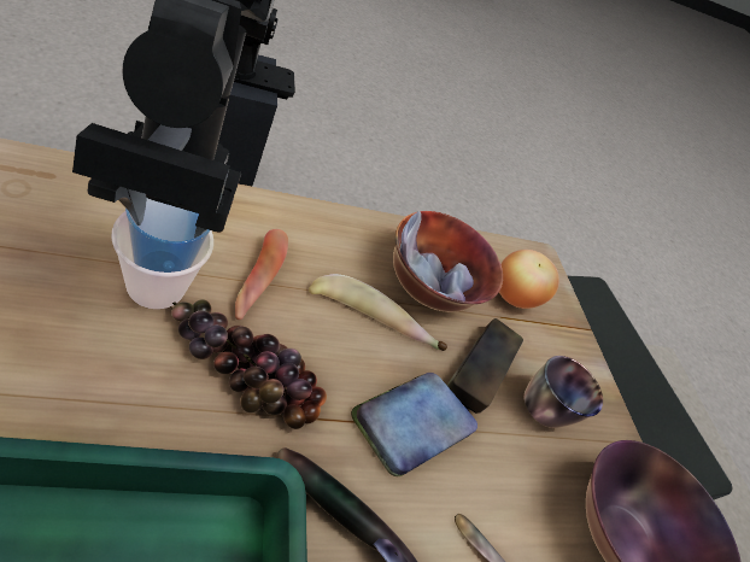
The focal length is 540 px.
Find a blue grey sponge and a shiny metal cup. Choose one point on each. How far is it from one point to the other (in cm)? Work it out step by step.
Blue grey sponge: pixel (431, 413), depth ≈ 56.0 cm
Shiny metal cup: pixel (549, 392), depth ≈ 58.4 cm
Offset in the image plane ≈ 13.4 cm
Depth offset = 58.4 − 56.0 = 2.4 cm
Total distance = √(offset in the image plane² + depth offset²) = √(13.4² + 2.4²) = 13.6 cm
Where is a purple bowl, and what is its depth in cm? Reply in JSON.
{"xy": [686, 530], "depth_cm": 55.8}
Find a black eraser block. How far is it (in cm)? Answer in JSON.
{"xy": [478, 376], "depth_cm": 60.4}
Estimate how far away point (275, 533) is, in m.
0.424
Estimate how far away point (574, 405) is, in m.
0.630
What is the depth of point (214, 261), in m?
0.618
